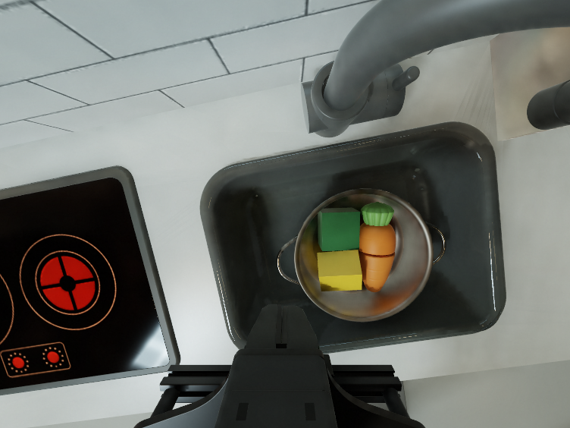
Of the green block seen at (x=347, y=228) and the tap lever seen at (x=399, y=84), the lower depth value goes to the tap lever.
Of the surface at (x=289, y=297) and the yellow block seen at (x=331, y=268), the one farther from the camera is the surface at (x=289, y=297).
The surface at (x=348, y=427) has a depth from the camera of 8 centimetres.
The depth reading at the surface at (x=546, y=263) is 19 centimetres.
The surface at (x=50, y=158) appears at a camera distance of 20 centimetres.
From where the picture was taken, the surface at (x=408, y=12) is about 7 centimetres away.
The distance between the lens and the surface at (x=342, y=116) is 14 centimetres.
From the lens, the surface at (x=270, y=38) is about 12 centimetres away.
